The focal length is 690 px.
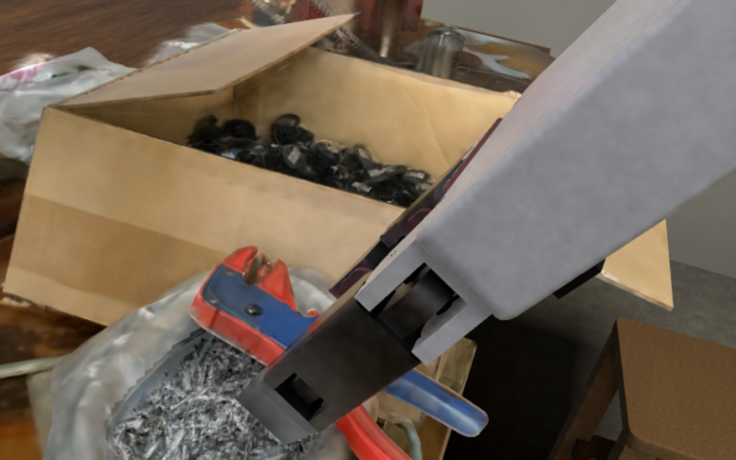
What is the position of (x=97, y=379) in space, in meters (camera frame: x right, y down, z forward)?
(-0.144, 0.080, 0.368)

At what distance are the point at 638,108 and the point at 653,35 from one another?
0.68 inches

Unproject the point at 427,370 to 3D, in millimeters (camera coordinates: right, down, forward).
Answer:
(39, 92, 452)

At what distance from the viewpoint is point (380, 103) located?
0.72 m

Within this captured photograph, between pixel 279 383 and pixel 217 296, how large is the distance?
9.9 centimetres

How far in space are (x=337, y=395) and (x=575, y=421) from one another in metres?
1.08

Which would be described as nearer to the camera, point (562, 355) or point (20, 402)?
point (20, 402)

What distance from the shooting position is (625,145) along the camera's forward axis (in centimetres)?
17.0

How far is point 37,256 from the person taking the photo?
50.7cm

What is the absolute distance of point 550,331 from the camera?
2036 millimetres

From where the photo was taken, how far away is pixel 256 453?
35.4 cm

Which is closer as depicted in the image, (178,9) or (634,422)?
(634,422)

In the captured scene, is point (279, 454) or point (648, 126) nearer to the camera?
point (648, 126)

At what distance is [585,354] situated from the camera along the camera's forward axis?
1.97 m

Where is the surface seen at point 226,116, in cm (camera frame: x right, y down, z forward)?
(-15.7, -12.6, 76.7)

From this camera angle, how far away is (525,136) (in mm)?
185

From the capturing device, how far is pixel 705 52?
152 millimetres

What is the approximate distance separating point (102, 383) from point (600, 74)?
0.30m

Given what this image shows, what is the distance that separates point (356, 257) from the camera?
45.5 centimetres

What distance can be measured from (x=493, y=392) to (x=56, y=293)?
1427mm

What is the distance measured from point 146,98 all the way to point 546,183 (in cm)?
36.3

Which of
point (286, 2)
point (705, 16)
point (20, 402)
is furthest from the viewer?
point (286, 2)

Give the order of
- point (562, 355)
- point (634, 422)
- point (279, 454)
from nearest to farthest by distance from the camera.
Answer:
point (279, 454) < point (634, 422) < point (562, 355)
